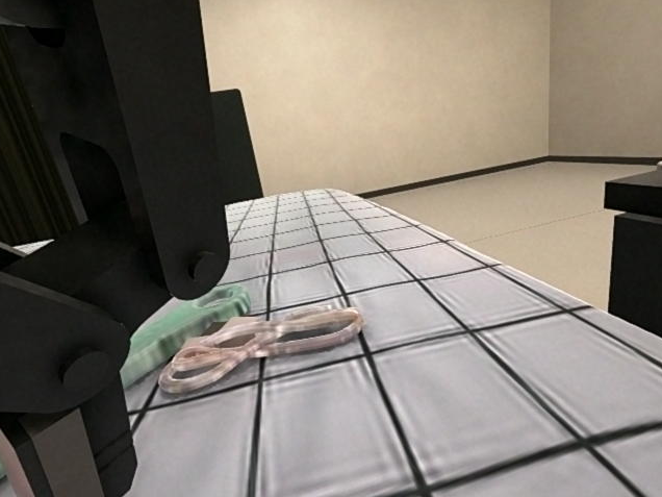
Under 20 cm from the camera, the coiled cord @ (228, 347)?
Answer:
Yep
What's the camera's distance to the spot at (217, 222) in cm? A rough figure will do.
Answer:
In camera coordinates, the spot at (217, 222) has a depth of 5 cm.
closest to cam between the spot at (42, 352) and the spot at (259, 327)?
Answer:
In the comparison between the spot at (42, 352) and the spot at (259, 327), the closer to the camera is the spot at (42, 352).
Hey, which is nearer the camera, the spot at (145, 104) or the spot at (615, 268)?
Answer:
When the spot at (145, 104) and the spot at (615, 268) are compared by distance to the camera, the closer is the spot at (145, 104).
